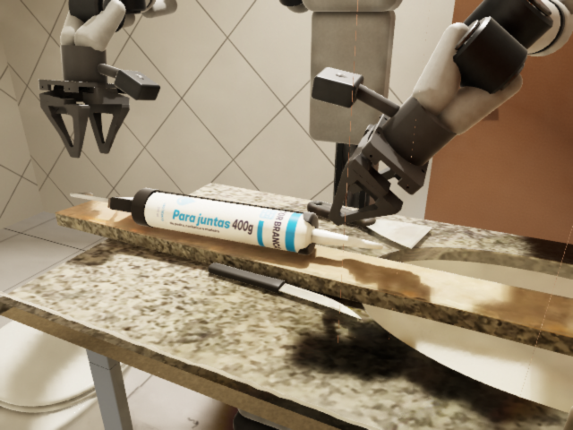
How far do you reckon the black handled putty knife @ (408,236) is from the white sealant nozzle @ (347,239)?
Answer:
14.4 centimeters
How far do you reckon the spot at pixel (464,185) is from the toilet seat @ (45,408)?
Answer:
149.3 centimeters
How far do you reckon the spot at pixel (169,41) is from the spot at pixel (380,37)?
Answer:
145.5 centimeters
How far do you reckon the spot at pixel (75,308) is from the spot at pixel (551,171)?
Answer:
157.2 centimeters
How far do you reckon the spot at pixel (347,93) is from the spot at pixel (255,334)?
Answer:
25.0 centimeters
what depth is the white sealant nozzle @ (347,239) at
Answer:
50.9 centimeters
